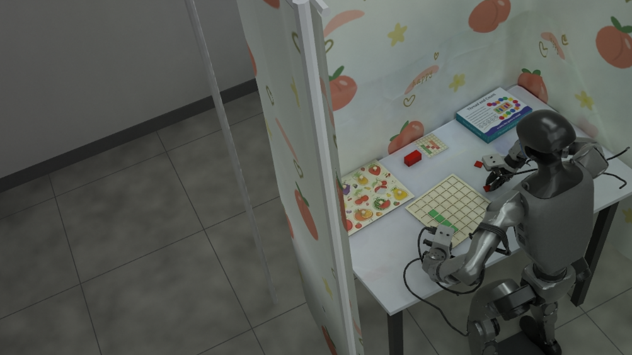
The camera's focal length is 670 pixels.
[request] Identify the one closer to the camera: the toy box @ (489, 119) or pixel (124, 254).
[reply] The toy box @ (489, 119).
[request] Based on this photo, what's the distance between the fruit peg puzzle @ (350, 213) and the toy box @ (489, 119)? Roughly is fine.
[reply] About 2 ft.
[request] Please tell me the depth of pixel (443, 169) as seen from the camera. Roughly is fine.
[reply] About 7 ft.
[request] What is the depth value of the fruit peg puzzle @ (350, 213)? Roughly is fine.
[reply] About 7 ft.
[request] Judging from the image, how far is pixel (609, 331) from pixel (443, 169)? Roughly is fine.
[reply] About 3 ft.
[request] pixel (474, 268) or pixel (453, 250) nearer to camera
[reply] Pixel (474, 268).
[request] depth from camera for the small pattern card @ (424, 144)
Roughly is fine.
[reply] About 8 ft.
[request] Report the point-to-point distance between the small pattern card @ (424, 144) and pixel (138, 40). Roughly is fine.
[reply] About 5 ft.
